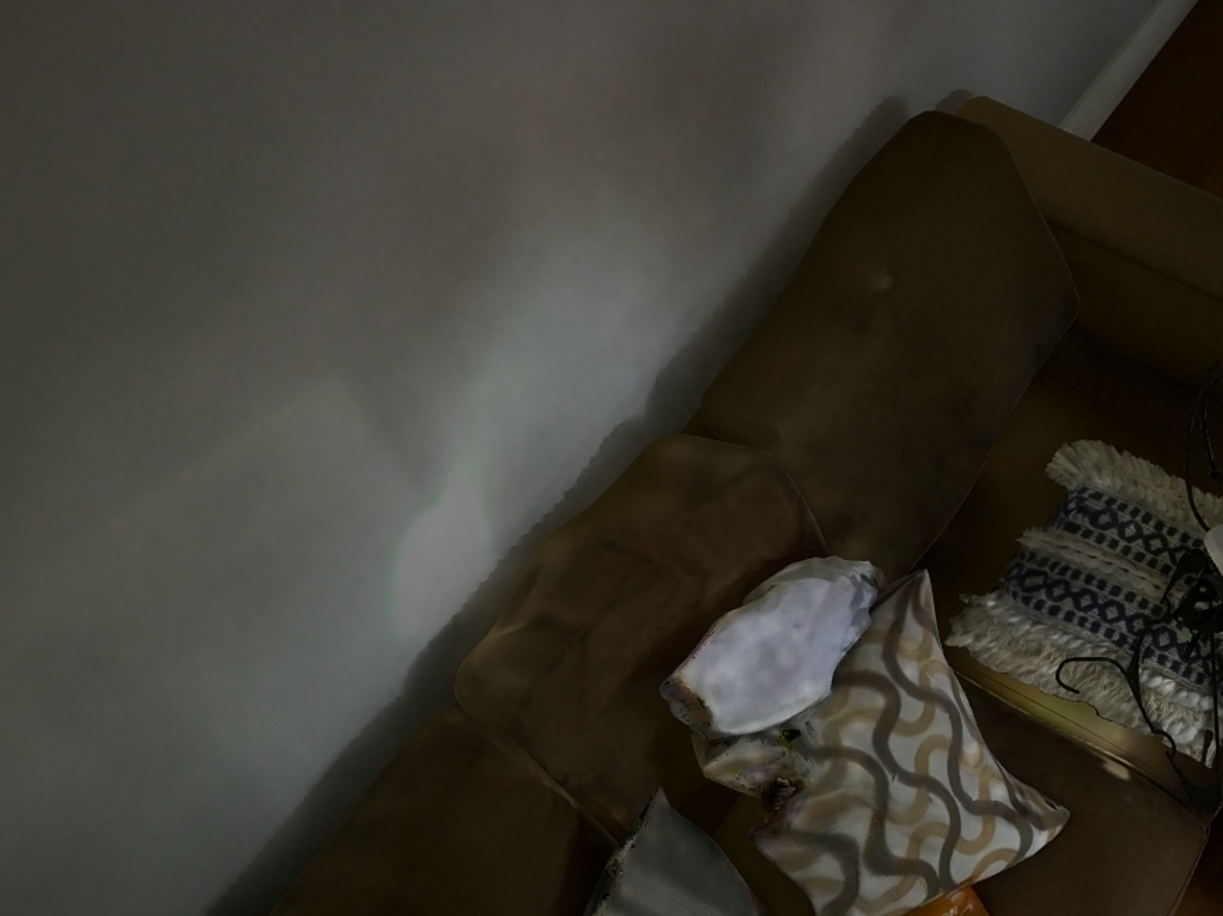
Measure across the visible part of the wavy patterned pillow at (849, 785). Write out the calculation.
Physical size ≈ 37.5 cm
Edges: (751, 844), (972, 712)
Apparent size = sqrt((972 - 751)^2 + (844 - 712)^2) = 257 px
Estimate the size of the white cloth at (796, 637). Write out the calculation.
Physical size ≈ 37.6 cm
Edges: (690, 727), (879, 568)
Apparent size = sqrt((879 - 690)^2 + (727 - 568)^2) = 247 px
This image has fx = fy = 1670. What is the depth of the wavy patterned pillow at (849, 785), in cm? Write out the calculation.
Depth = focal length * physical size / apparent size = 1670 * 37.5 / 257 = 243.7 cm
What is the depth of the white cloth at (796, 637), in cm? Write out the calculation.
Depth = focal length * physical size / apparent size = 1670 * 37.6 / 247 = 254.2 cm
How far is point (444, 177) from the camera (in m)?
1.891
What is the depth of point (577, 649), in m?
2.305
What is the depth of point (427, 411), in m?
2.083
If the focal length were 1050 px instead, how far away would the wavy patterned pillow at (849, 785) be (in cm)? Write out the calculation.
Depth = focal length * physical size / apparent size = 1050 * 37.5 / 257 = 153.2 cm
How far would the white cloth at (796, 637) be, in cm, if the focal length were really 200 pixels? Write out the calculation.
Depth = focal length * physical size / apparent size = 200 * 37.6 / 247 = 30.4 cm
